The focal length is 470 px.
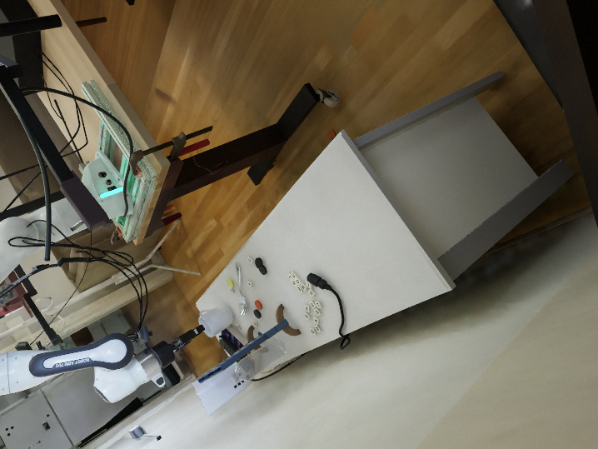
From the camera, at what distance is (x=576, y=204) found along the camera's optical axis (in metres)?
1.25

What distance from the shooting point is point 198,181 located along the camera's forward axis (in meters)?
1.64

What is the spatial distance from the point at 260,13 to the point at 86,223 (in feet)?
4.20

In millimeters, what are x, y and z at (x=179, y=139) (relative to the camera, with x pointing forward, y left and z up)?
(1311, 334, 237)

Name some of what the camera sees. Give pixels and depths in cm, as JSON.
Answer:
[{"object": "black power cord", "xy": [324, 285], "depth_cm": 112.1}, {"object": "white mug", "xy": [211, 325], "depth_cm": 158.4}]

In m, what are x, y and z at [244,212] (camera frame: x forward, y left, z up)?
(2.553, 0.297, 0.068)

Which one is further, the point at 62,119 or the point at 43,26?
the point at 62,119

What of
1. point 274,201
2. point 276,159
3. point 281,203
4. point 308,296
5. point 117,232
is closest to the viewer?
point 281,203

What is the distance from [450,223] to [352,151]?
0.26 meters

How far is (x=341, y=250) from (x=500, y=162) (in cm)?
44.2

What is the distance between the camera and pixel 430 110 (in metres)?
1.06

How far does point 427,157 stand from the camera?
3.363 ft

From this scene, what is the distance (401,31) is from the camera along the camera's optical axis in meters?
1.41

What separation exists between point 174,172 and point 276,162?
2.542ft

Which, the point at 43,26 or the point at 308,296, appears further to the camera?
the point at 43,26

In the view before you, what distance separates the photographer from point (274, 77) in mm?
1916

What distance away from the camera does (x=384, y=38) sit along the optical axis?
146.8 centimetres

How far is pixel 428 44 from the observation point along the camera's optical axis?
1.37 metres
